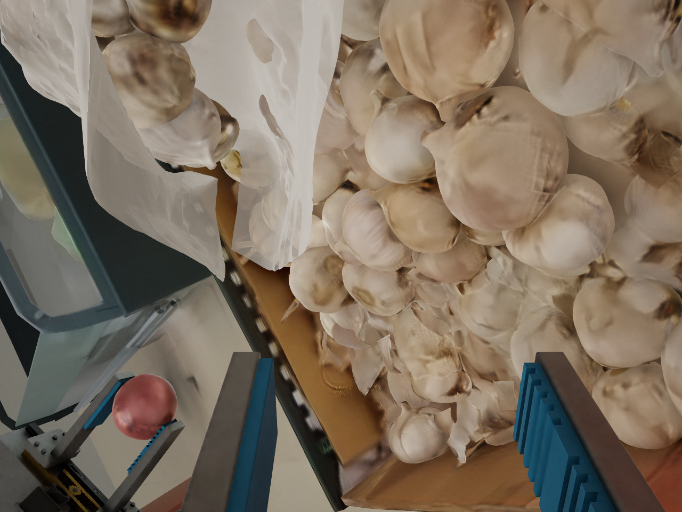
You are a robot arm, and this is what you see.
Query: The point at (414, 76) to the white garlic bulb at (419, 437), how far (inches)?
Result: About 11.1 inches
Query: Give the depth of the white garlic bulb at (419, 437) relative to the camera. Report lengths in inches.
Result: About 18.1 inches
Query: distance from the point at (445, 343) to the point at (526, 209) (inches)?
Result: About 7.6 inches
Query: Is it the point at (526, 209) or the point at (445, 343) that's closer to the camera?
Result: The point at (526, 209)
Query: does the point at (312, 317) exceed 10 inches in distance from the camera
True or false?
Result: True
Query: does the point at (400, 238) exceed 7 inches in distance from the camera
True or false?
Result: True
